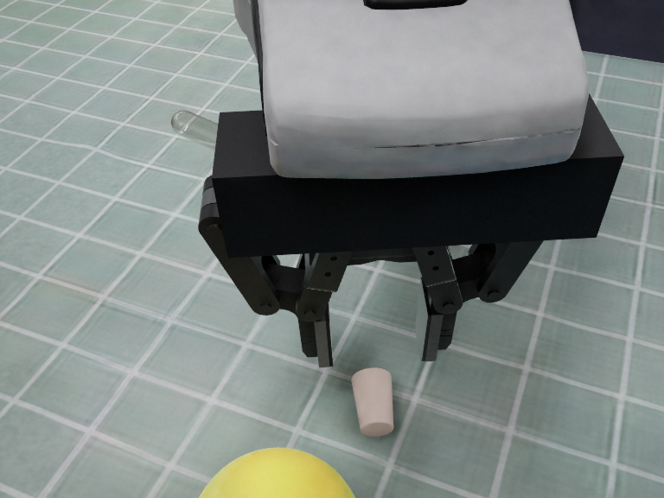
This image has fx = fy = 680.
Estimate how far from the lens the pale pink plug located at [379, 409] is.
~12.3 inches
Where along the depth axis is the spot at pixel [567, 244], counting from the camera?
~16.2 inches
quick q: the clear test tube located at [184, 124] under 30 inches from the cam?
Yes
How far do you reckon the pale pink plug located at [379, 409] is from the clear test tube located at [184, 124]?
~10.6 inches
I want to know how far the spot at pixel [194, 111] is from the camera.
~20.8 inches
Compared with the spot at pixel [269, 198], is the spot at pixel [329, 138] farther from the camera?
No
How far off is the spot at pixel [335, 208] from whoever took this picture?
~6.1 inches
